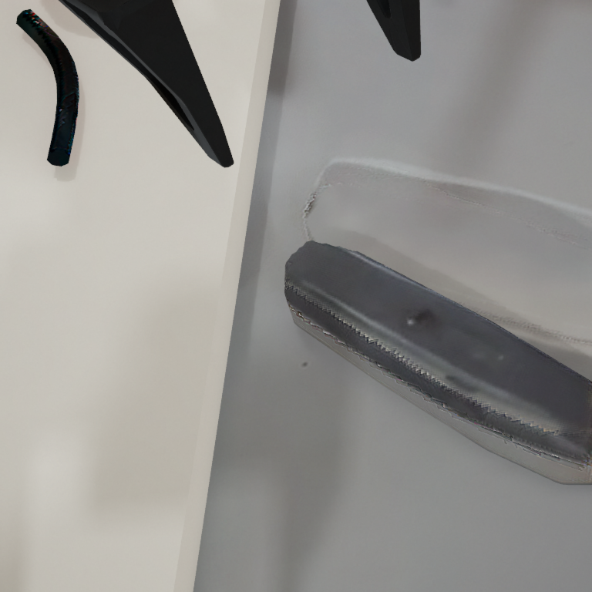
Q: Report the depth value at the grey utility knife located at [505, 417].
(A) 66 cm (B) 230 cm (C) 123 cm
A: A
Q: Estimate the distance from the camera to the point at [70, 85].
(A) 44 cm (B) 82 cm (C) 284 cm (D) 152 cm
A: B
Q: Which one is more distant from the lens: the point at [381, 316] or the point at [132, 89]?
(A) the point at [381, 316] (B) the point at [132, 89]
A: B
Q: How far from the point at [70, 85] is the grey utility knife located at [505, 417]?
(A) 24 cm (B) 12 cm
A: A
